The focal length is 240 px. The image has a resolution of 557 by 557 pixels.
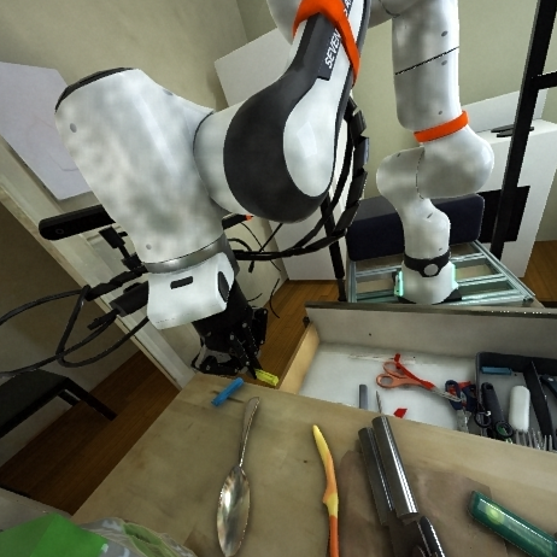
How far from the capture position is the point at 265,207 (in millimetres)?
222

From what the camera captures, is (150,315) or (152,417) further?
(152,417)

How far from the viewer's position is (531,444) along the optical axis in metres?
0.309

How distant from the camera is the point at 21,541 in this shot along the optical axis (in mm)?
141

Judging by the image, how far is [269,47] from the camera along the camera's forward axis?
1686 millimetres

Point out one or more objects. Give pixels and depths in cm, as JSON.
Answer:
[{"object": "white rounded utensil handle", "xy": [519, 394], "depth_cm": 38.2}, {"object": "metal spoon", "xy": [238, 519], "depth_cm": 26.4}, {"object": "green lighter", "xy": [478, 505], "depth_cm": 17.9}]

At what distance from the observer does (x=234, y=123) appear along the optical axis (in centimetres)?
21.1

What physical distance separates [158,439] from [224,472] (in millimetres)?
156

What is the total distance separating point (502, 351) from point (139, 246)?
0.717 m

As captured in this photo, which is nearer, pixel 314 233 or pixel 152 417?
pixel 314 233

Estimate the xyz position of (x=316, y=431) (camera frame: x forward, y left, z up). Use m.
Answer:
(0.314, -0.060, -0.226)

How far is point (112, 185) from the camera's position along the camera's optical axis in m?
0.226

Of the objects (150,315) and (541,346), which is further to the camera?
(541,346)

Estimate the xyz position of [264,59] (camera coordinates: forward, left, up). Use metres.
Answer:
(1.730, 0.026, 1.260)

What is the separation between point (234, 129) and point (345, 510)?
15.24 inches

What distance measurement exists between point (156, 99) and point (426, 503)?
1.493 feet

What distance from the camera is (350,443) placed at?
0.954 feet

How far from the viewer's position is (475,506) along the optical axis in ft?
0.588
